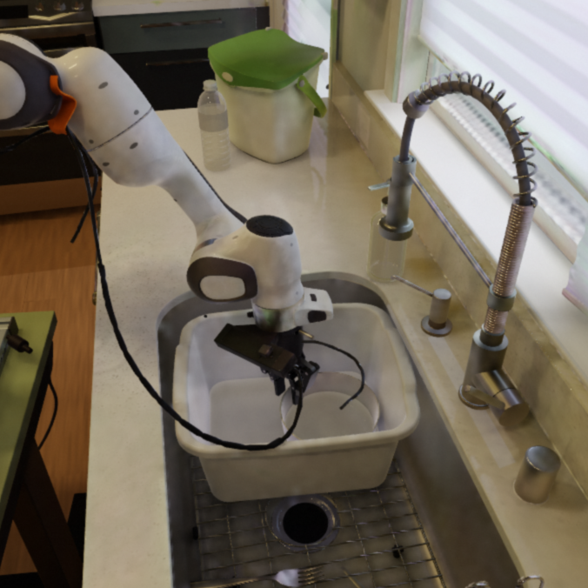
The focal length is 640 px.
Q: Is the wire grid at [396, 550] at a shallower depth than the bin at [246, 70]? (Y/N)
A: Y.
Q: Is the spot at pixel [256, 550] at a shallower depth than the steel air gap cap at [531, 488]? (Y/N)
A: N.
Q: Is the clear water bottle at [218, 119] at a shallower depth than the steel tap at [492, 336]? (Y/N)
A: N.
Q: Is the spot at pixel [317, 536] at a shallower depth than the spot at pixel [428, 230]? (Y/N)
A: Y.
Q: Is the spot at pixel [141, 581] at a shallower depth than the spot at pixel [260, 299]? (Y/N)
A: Y.
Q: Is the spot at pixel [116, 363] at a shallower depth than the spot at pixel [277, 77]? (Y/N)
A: Y.
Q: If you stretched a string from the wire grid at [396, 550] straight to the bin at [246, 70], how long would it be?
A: ~101.0 centimeters.
